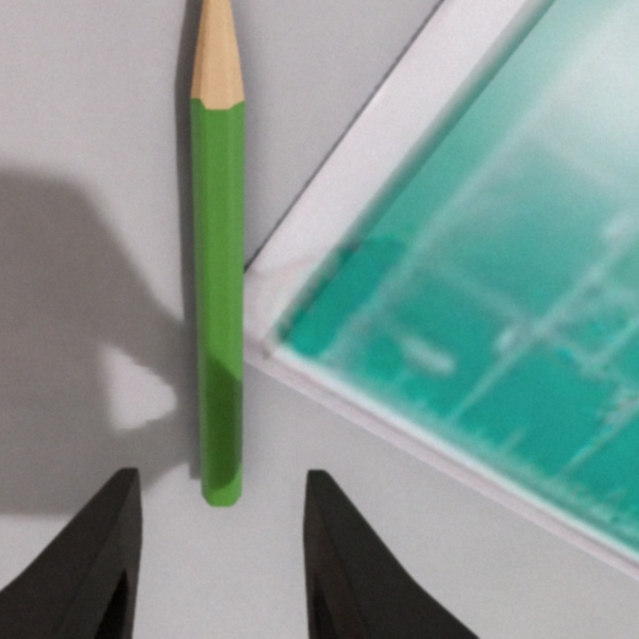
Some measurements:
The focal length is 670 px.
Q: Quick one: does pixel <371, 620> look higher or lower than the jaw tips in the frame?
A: Lower
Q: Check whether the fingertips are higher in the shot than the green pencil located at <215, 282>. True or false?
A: False
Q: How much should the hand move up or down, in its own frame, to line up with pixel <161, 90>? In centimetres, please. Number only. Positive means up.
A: 6.0
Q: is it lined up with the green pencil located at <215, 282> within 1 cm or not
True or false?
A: False
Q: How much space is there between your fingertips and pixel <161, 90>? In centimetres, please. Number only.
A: 6.5
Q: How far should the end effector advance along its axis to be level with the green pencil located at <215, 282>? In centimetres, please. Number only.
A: 1.4
